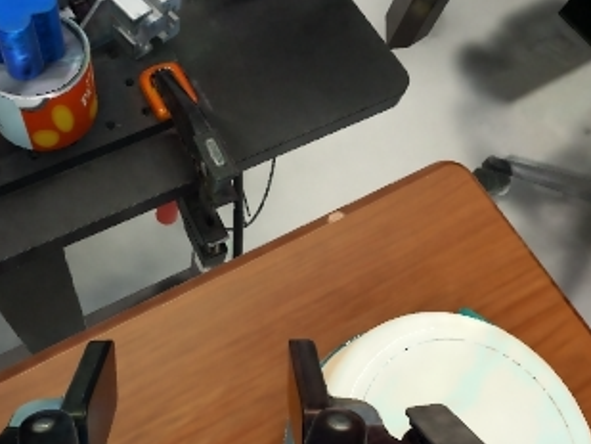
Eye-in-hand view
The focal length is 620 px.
What distance separates the blue lobed block @ (18, 22) from the camera? A rough figure will do.

Measured from the camera, the blue lobed block @ (18, 22) is 0.30 meters away.

The surface at (167, 54) farther than the surface at (203, 286) by? A rough figure will do.

The range offset of the surface at (167, 54) beyond the surface at (203, 286) is 0.10 meters.

Say the depth of the surface at (117, 31). A rough figure will do.

The distance from the camera to the surface at (117, 31) is 0.40 meters.

For this image, determine the depth of the surface at (266, 37). A rough figure will do.

The camera is separated from the surface at (266, 37) by 0.46 meters.

How far is the blue lobed block @ (18, 22) located from the surface at (167, 54)? A rough figure will do.

distance from the blue lobed block @ (18, 22) to the surface at (167, 54) is roughly 0.13 meters

How much distance separates the camera from the surface at (339, 186)? A rough figure will do.

Along the camera's viewing axis, the surface at (339, 186) is 1.25 meters out.

